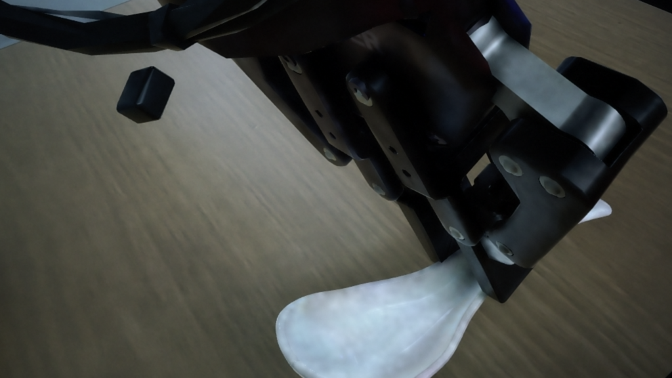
(1) I'm wondering how far the spot at pixel (413,237) is from the spot at pixel (210,257).
(a) 47 millimeters
(b) 88 millimeters
(c) 307 millimeters
(d) 164 millimeters
Solution: b
(2) how far away is the spot at pixel (254,67) from the spot at pixel (302,321)
(a) 74 millimeters
(b) 151 millimeters
Solution: a
(3) Is the spot at pixel (525,152) farther from the camera than the spot at pixel (374,321), or is it the other way around?
(a) the spot at pixel (525,152)
(b) the spot at pixel (374,321)
Solution: b
(4) Seen from the camera, which is farther off, the spot at pixel (156,19) or the spot at pixel (210,257)?
(a) the spot at pixel (210,257)
(b) the spot at pixel (156,19)
Solution: a
(5) Could you estimate how far the spot at pixel (413,237) is from the camera?
(a) 347 millimeters
(b) 487 millimeters
(c) 247 millimeters
Solution: a
